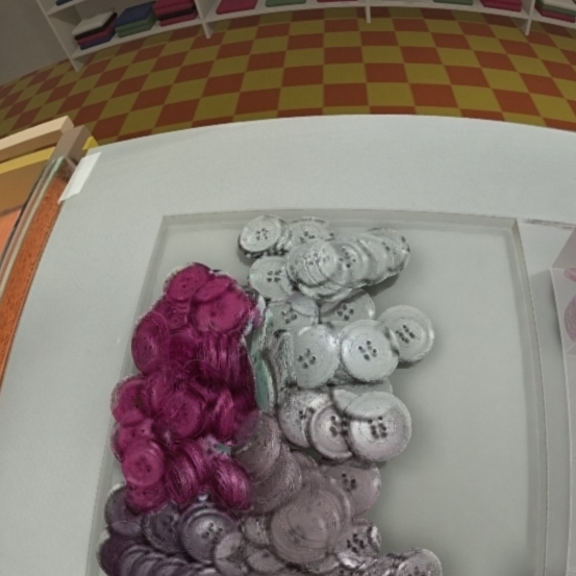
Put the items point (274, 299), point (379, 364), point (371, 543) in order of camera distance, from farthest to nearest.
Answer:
point (274, 299), point (379, 364), point (371, 543)

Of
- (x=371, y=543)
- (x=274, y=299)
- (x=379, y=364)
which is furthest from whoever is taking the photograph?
(x=274, y=299)

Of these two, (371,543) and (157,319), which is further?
(157,319)

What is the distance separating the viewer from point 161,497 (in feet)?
0.513

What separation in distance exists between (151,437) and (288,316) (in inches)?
3.13

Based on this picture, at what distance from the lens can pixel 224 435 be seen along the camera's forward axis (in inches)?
6.15

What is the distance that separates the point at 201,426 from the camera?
15.8 cm

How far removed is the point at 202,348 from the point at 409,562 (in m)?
0.118

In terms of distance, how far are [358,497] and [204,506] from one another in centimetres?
5.9

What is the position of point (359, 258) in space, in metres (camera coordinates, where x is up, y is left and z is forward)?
(0.013, -0.032, 0.192)

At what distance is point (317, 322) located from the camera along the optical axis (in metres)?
0.192

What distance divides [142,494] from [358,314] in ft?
0.398

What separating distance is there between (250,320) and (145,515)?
0.309 feet

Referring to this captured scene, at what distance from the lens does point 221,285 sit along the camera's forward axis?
0.188 meters

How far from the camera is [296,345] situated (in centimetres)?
17.6

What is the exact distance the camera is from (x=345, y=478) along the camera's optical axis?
0.154 m

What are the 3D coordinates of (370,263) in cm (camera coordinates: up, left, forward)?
(1.2, -3.6, 19.1)

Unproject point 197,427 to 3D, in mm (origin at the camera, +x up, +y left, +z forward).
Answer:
(-53, 35, 158)

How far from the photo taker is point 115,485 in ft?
0.536

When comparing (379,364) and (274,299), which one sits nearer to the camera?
(379,364)

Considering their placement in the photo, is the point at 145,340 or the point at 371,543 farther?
the point at 145,340

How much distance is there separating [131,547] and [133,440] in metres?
0.045

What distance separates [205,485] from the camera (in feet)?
0.474
